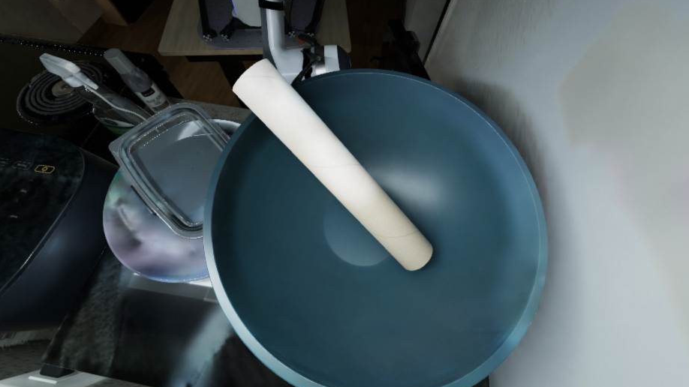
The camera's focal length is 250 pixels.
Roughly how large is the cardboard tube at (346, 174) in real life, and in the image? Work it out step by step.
Real size ≈ 26.0 cm
Edges: (246, 71), (428, 260)
Size in the image = √((428 - 246)² + (260 - 71)²) = 262 px
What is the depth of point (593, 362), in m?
0.197
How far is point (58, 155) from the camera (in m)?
0.343
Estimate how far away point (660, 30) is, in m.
0.189
